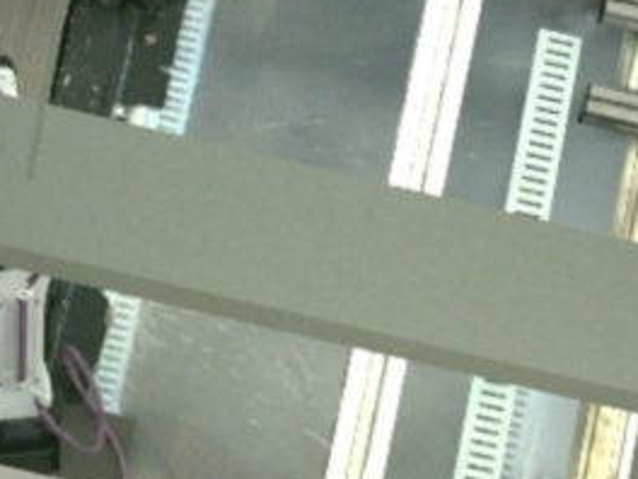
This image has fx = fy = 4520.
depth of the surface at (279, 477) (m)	4.19
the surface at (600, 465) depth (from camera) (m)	4.25
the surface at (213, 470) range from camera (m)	4.19
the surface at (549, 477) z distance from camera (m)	4.23
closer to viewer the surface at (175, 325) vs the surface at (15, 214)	surface at (15, 214)
